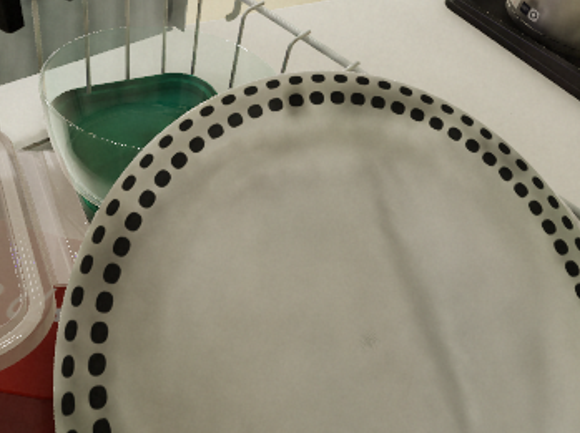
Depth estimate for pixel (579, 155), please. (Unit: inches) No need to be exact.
Approximately 21 inches

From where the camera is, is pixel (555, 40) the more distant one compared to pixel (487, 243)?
Yes

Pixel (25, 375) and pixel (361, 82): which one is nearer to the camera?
Pixel (25, 375)

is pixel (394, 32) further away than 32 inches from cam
No

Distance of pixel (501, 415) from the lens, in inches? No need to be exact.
Approximately 11 inches

